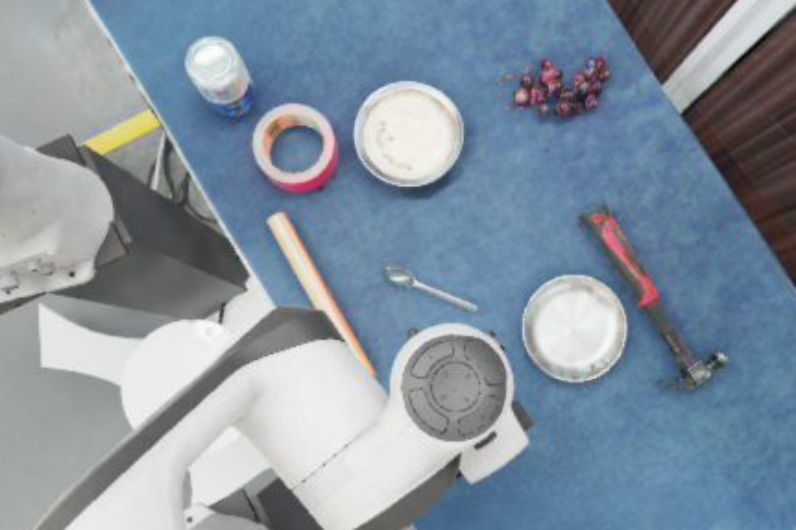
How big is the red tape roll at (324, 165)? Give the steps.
Real size: about 10.9 cm
Opposite edges: (264, 114), (328, 179)
Apparent size = sqrt((328 - 264)^2 + (179 - 114)^2) = 91 px
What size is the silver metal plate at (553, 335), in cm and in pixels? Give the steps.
Real size: about 13.9 cm
Opposite edges: (574, 275), (574, 381)
Apparent size = 381 - 275 = 106 px
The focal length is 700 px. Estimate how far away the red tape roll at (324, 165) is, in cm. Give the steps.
Distance = focal length * real size / apparent size = 700 * 10.9 / 91 = 83.8 cm
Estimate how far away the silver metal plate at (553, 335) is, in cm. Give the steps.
Distance = focal length * real size / apparent size = 700 * 13.9 / 106 = 91.8 cm
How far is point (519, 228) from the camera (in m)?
0.927
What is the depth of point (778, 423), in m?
0.932
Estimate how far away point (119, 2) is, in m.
0.913
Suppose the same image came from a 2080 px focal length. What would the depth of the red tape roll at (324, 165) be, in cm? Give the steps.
Distance = focal length * real size / apparent size = 2080 * 10.9 / 91 = 249.1 cm
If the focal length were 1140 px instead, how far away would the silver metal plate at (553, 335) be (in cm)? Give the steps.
Distance = focal length * real size / apparent size = 1140 * 13.9 / 106 = 149.5 cm
